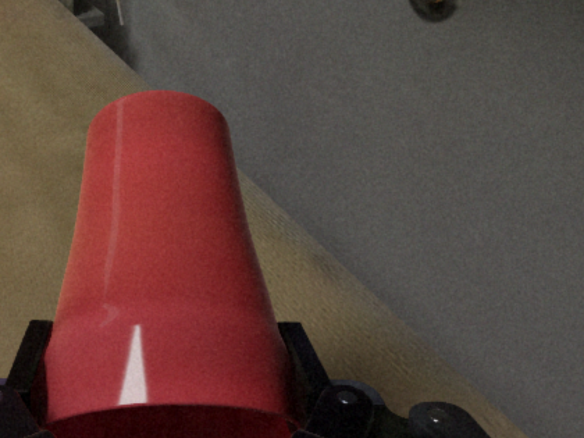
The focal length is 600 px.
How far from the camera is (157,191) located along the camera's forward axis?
0.588 ft

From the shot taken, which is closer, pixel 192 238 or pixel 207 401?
pixel 207 401

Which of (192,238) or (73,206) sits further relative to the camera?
(73,206)

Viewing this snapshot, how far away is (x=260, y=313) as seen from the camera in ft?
0.573

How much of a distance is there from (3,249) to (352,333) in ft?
0.757

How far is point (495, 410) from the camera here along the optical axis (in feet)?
1.196

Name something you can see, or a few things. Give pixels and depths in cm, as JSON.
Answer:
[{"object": "red cup", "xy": [206, 330], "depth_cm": 15.6}]

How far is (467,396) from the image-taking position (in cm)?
36.8

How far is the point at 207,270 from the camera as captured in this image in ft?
0.552

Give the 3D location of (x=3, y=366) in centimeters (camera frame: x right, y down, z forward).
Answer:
(-15.9, 8.2, 32.2)

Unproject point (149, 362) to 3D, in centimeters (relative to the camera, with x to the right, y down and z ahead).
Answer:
(-3.5, 3.4, 14.8)

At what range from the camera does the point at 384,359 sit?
377 mm

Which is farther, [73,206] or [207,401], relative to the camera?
[73,206]

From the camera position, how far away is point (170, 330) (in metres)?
0.153

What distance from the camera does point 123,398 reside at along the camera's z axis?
14.4 centimetres

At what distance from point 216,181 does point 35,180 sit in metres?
0.318

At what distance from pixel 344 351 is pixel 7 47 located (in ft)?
1.727

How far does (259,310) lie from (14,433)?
0.233ft
